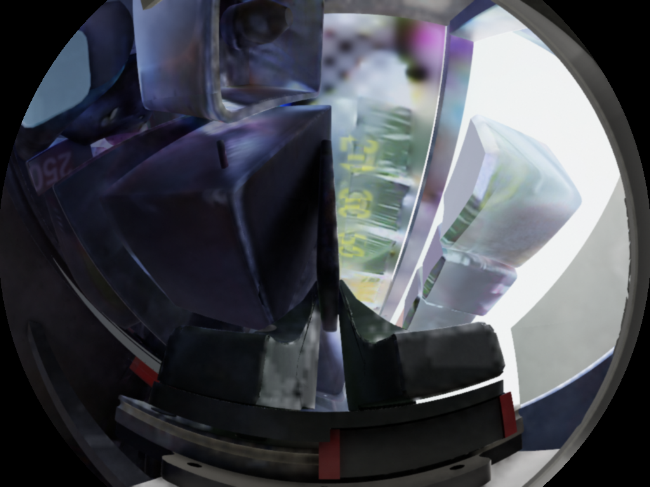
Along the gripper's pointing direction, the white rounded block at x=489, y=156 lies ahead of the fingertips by 0.087 m.
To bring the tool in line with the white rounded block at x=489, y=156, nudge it right.
